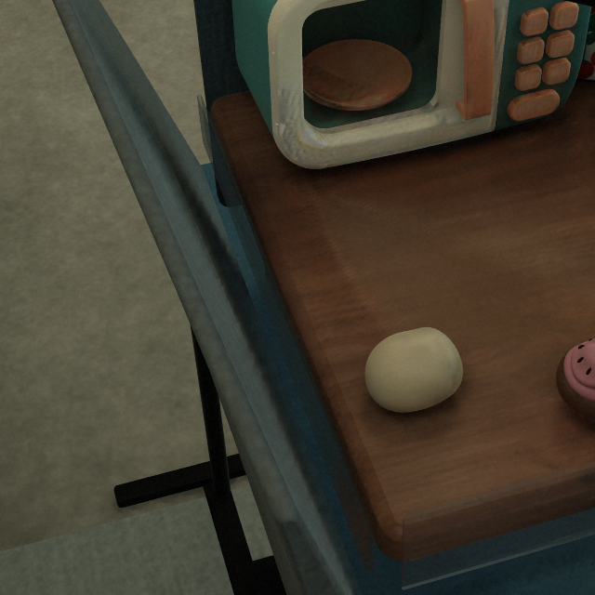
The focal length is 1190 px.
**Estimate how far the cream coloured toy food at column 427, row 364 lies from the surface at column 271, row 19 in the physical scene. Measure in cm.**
That's roughly 22.9 cm.

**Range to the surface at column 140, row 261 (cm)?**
170.1 cm.

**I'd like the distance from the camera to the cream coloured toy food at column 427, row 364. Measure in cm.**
That's 64.1 cm.

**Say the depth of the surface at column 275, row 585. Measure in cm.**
Estimated at 132.5 cm.

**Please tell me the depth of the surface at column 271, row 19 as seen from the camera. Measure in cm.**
Roughly 70.8 cm from the viewpoint.

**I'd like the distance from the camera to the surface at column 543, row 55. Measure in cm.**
The depth is 78.5 cm.

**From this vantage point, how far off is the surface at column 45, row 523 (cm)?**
Approximately 140.3 cm.

